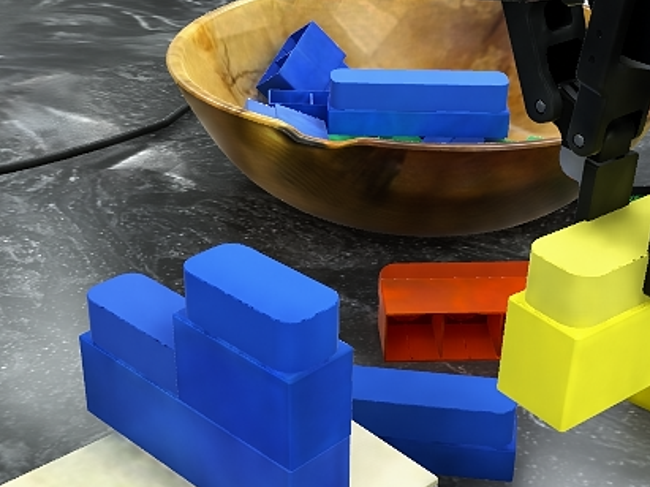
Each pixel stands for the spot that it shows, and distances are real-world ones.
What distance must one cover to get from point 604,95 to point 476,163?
0.31 m

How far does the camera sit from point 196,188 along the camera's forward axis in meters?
0.85

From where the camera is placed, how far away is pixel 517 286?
26.21 inches

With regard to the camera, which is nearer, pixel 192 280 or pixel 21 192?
pixel 192 280

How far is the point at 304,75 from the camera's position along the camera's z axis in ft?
2.97

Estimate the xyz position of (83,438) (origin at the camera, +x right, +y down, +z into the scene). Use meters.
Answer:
(-0.120, 0.097, 0.593)

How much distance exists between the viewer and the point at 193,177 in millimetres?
865

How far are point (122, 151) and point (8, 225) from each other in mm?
136

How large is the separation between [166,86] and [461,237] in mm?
355

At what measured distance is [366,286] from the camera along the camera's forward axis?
2.389ft

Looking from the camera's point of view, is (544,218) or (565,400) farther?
(544,218)

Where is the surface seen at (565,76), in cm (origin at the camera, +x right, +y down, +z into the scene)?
(8.5, -5.9, 42.3)

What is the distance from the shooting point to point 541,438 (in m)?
0.59

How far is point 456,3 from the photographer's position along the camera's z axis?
980 millimetres

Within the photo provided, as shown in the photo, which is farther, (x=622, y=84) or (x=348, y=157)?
(x=348, y=157)

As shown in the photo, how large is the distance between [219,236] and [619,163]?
41.7 centimetres

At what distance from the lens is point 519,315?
0.40 meters

